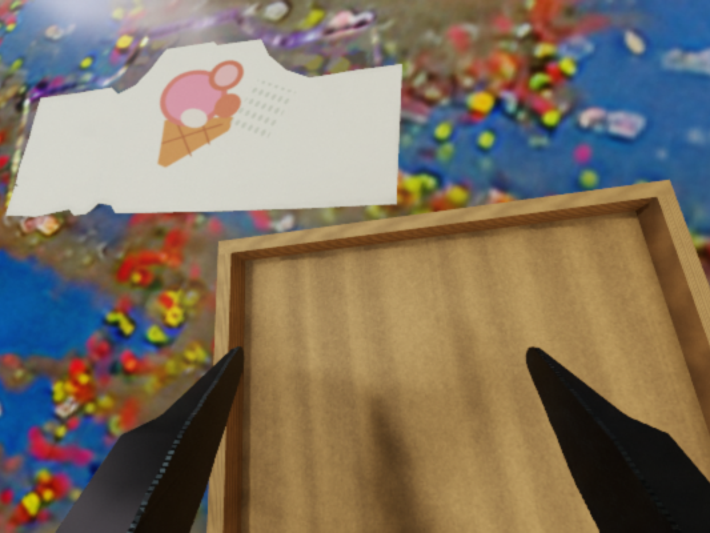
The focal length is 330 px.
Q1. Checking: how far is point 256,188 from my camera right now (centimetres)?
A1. Close to 23.1 centimetres.

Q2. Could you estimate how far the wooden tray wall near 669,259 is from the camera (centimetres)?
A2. I'd estimate 15.7 centimetres.

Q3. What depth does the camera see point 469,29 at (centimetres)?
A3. 23.5 centimetres from the camera.

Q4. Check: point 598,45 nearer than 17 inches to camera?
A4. Yes

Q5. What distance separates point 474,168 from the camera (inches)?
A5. Estimated at 8.2 inches.

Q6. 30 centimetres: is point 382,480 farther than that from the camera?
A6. No

